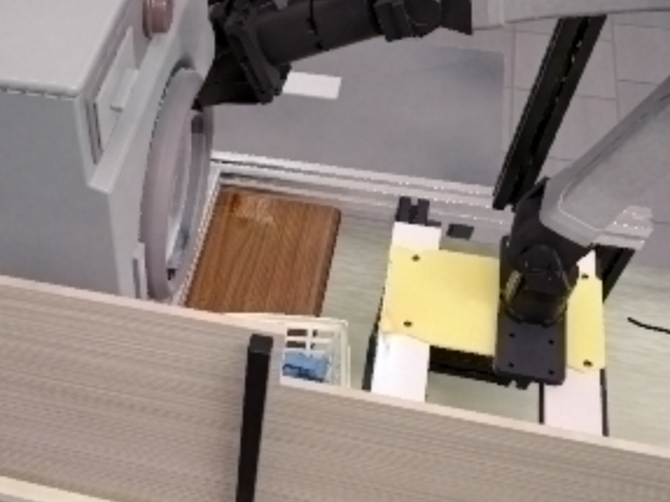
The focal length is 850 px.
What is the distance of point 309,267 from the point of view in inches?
45.53

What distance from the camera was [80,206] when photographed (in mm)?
693

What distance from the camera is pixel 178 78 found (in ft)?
2.81

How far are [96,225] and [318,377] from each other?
351 millimetres

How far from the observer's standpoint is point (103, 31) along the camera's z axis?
654mm

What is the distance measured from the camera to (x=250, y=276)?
3.720 feet

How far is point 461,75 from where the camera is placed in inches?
66.38

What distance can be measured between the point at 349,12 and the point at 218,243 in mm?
464

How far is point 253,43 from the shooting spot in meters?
0.80

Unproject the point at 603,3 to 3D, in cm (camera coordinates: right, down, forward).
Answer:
(19.2, -18.2, 73.2)

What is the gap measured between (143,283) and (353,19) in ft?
1.02

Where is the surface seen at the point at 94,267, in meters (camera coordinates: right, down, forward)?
(-0.218, 0.013, 0.749)

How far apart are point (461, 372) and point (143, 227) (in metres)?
0.57

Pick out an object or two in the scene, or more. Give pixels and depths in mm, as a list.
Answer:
- white plastic basket (342,330): 1023 mm
- washing machine door (180,183): 969 mm
- washing machine soap drawer (106,96): 662 mm

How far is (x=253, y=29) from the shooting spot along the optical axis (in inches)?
31.71
